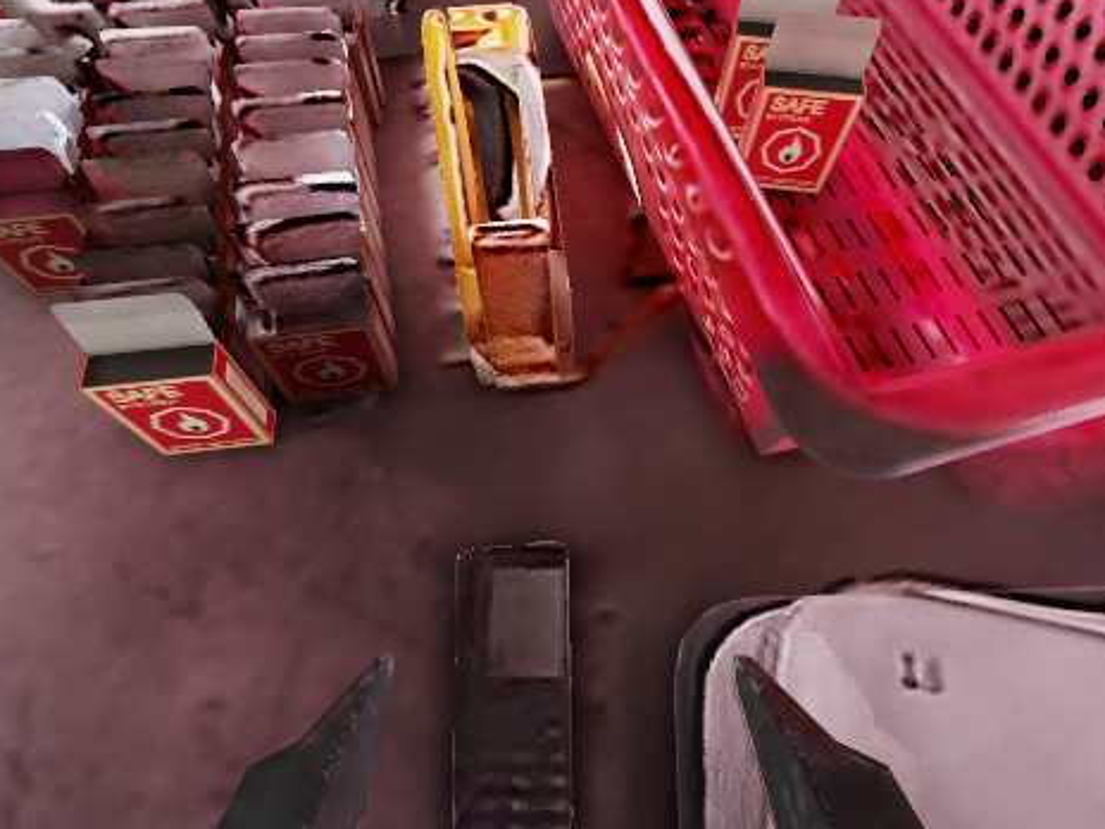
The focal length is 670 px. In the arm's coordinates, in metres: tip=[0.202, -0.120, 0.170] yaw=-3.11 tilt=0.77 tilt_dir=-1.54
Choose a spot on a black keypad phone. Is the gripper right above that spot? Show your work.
Black keypad phone: at (532, 584)
Spot straight below the gripper: (553, 705)
Error right in the image ≈ -0.010 m
Error up in the image ≈ 0.051 m
Image right, in the arm's axes = (cos(yaw), sin(yaw)) = (cos(-3.11), sin(-3.11)) = (-1.000, -0.032)
Image up, in the arm's axes = (-sin(yaw), cos(yaw)) = (0.032, -1.000)
Move = error right * image right + error up * image up = -0.010 * (-1.000, -0.032) + 0.051 * (0.032, -1.000) = (0.012, -0.051) m
Target = tip + move = (0.202, -0.120) + (0.012, -0.051) = (0.214, -0.171) m
Distance to move = sqrt(0.012^2 + (-0.051)^2) = 0.052 m
Lined up (within 0.02 m)? 0.052 >= 0.02, so no
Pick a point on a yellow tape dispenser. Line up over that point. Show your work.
Yellow tape dispenser: at (510, 270)
Spot straight below the gripper: (553, 705)
Error right in the image ≈ -0.020 m
Error up in the image ≈ 0.175 m
Image right, in the arm's axes = (cos(yaw), sin(yaw)) = (cos(-3.11), sin(-3.11)) = (-1.000, -0.032)
Image up, in the arm's axes = (-sin(yaw), cos(yaw)) = (0.032, -1.000)
Move = error right * image right + error up * image up = -0.020 * (-1.000, -0.032) + 0.175 * (0.032, -1.000) = (0.026, -0.174) m
Target = tip + move = (0.202, -0.120) + (0.026, -0.174) = (0.228, -0.294) m
Distance to move = sqrt(0.026^2 + (-0.174)^2) = 0.176 m
Lined up already (within 0.02 m)? 0.176 >= 0.02, so no
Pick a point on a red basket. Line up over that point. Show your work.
Red basket: at (682, 191)
Spot straight below the gripper: (553, 705)
Error right in the image ≈ 0.043 m
Error up in the image ≈ 0.152 m
Image right, in the arm's axes = (cos(yaw), sin(yaw)) = (cos(-3.11), sin(-3.11)) = (-1.000, -0.032)
Image up, in the arm's axes = (-sin(yaw), cos(yaw)) = (0.032, -1.000)
Move = error right * image right + error up * image up = 0.043 * (-1.000, -0.032) + 0.152 * (0.032, -1.000) = (-0.038, -0.153) m
Target = tip + move = (0.202, -0.120) + (-0.038, -0.153) = (0.164, -0.273) m
Distance to move = sqrt((-0.038)^2 + (-0.153)^2) = 0.158 m
Lined up already (within 0.02 m)? 0.158 >= 0.02, so no
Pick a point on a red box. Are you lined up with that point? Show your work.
Red box: at (815, 79)
Spot straight below the gripper: (553, 705)
Error right in the image ≈ 0.152 m
Error up in the image ≈ 0.328 m
Image right, in the arm's axes = (cos(yaw), sin(yaw)) = (cos(-3.11), sin(-3.11)) = (-1.000, -0.032)
Image up, in the arm's axes = (-sin(yaw), cos(yaw)) = (0.032, -1.000)
Move = error right * image right + error up * image up = 0.152 * (-1.000, -0.032) + 0.328 * (0.032, -1.000) = (-0.142, -0.333) m
Target = tip + move = (0.202, -0.120) + (-0.142, -0.333) = (0.060, -0.453) m
Distance to move = sqrt((-0.142)^2 + (-0.333)^2) = 0.362 m
Lined up (within 0.02 m)? 0.362 >= 0.02, so no
